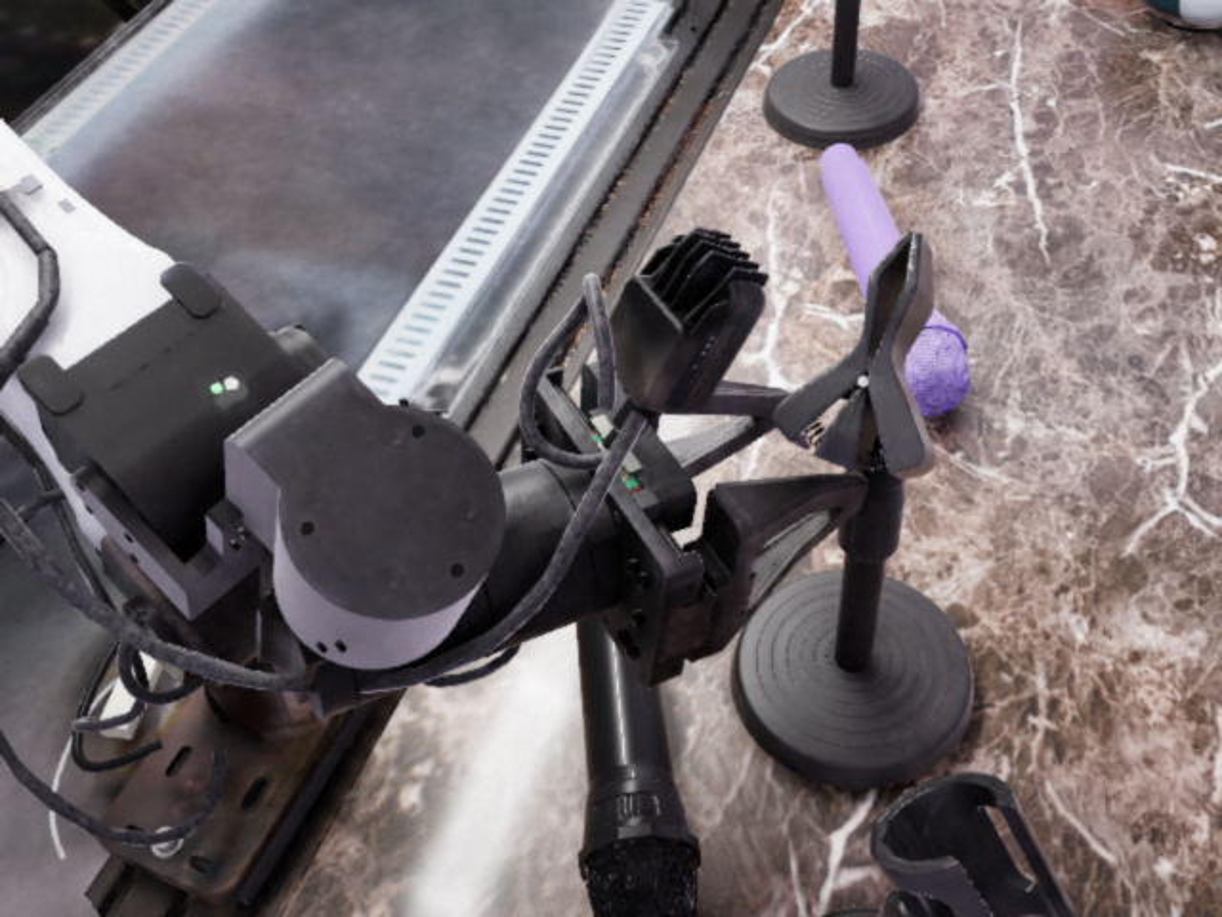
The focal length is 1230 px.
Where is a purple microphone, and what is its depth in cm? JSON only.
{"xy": [850, 205], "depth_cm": 76.0}
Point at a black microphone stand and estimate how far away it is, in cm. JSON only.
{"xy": [871, 711], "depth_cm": 54.8}
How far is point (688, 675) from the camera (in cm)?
58.9
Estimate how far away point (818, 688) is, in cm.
55.7
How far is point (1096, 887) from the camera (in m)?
0.509
